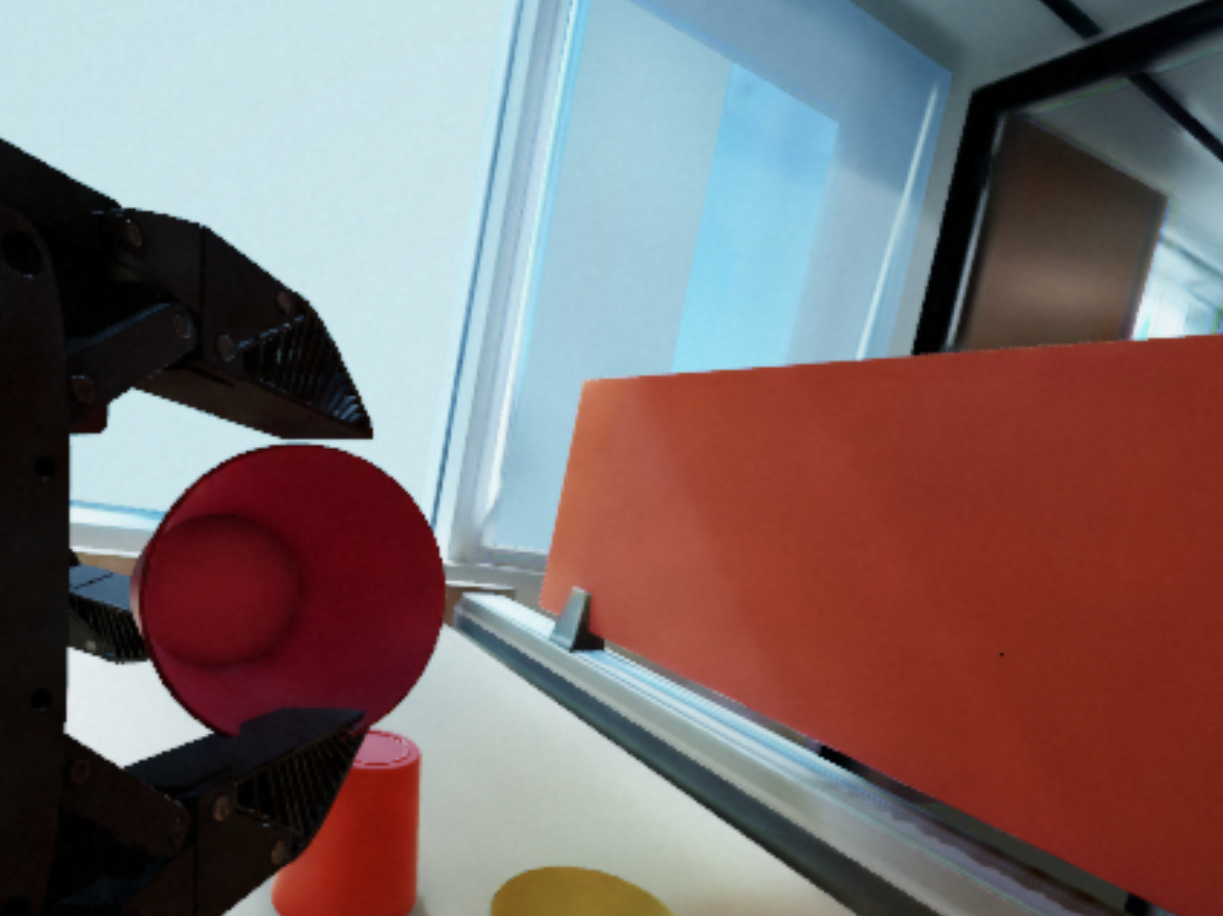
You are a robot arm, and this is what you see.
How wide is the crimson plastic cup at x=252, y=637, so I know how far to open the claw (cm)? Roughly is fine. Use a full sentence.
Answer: The width of the crimson plastic cup at x=252, y=637 is 8 cm.
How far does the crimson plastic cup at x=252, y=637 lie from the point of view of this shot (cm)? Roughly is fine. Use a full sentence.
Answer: The distance between the camera and the crimson plastic cup at x=252, y=637 comes out to 23 cm.
